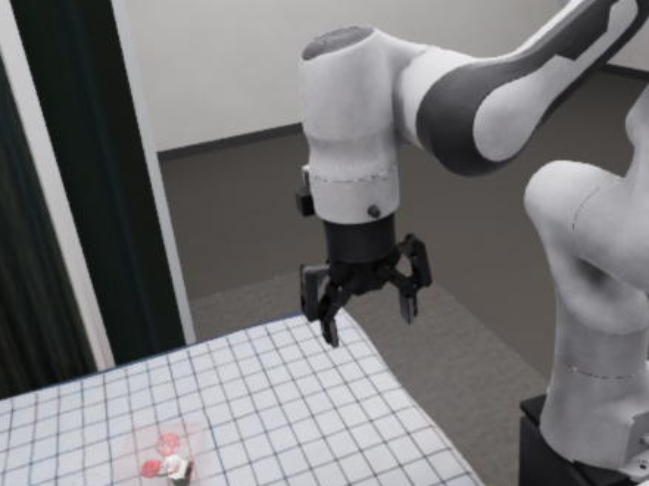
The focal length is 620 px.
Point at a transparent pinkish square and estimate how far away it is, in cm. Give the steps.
Position in the image: (174, 457)
Edges: (112, 470), (211, 465)
Apparent span = √((211 - 112)² + (470 - 465)²) = 99 px
Real span ≈ 14.5 cm
Depth = focal length · real span / apparent span = 620 · 14.5 / 99 = 90.8 cm
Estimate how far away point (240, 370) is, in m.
1.112
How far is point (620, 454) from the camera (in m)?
0.806
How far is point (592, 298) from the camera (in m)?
0.779
